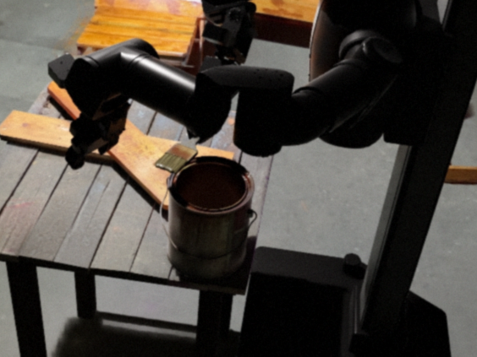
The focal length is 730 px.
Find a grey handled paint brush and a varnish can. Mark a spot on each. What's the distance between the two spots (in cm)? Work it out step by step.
Grey handled paint brush: pixel (170, 163), depth ≈ 140.0 cm
Varnish can: pixel (213, 240), depth ≈ 142.3 cm
Difference in the image plane ≈ 17.2 cm
Depth difference = 142.3 − 140.0 = 2.3 cm
Straight-line distance = √(difference in the image plane² + depth difference²) = √(17.2² + 2.3²) = 17.4 cm
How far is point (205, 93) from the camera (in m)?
1.040
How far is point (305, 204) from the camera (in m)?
2.918
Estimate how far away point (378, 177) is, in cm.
311.1
